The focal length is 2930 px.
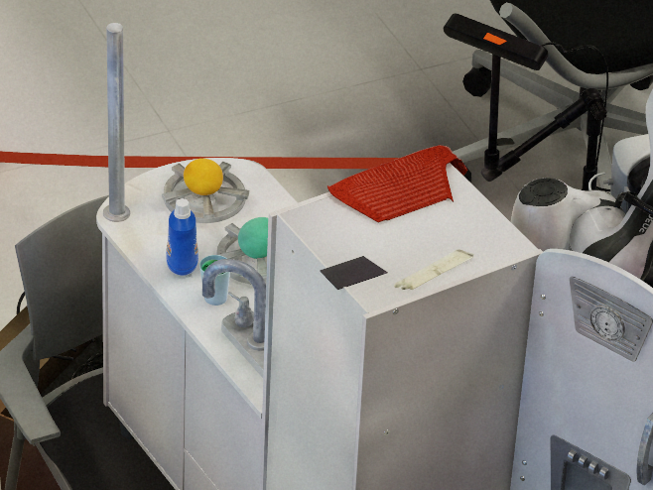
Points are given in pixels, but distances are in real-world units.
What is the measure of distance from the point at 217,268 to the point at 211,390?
0.230m

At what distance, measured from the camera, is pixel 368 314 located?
3.913 meters

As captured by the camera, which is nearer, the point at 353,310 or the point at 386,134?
the point at 353,310

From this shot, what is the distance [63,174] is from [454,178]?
6.955ft

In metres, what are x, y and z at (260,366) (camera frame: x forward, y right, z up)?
(4.370, -0.098, -0.181)

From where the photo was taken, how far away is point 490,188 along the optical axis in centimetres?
616.5

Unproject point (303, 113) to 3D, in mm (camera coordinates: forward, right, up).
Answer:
(6339, -50, 284)

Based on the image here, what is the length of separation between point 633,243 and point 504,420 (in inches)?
12.45

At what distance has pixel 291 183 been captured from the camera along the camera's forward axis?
615.1cm

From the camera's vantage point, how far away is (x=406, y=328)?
3.964m

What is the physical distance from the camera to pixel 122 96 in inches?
177.41

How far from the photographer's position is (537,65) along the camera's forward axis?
4.656 metres

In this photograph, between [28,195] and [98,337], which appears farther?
[28,195]

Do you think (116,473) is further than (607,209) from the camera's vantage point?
Yes

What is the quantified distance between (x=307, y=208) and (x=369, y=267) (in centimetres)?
15.1

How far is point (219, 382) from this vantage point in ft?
14.533

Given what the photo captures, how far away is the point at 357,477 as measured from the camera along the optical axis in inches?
161.31
